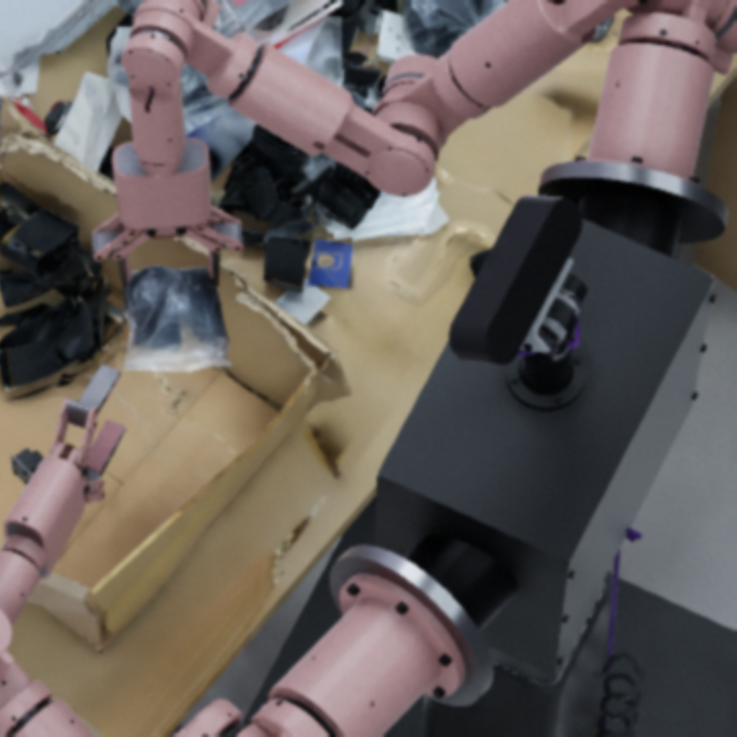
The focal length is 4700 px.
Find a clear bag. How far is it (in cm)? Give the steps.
Position in the image: (158, 340)
Opposite edges: (177, 268), (177, 370)
Apparent size = 370 − 268 = 102 px
True size ≈ 9.9 cm
Depth = focal length × true size / apparent size = 4700 × 9.9 / 102 = 456.2 cm
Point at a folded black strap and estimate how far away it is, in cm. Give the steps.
Position in the image: (48, 342)
Opposite edges: (0, 369), (117, 307)
Apparent size = √((117 − 0)² + (369 − 307)²) = 132 px
True size ≈ 13.7 cm
Depth = focal length × true size / apparent size = 4700 × 13.7 / 132 = 487.8 cm
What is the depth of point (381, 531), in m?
4.04
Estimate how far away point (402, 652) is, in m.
3.91
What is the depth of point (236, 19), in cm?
477.2
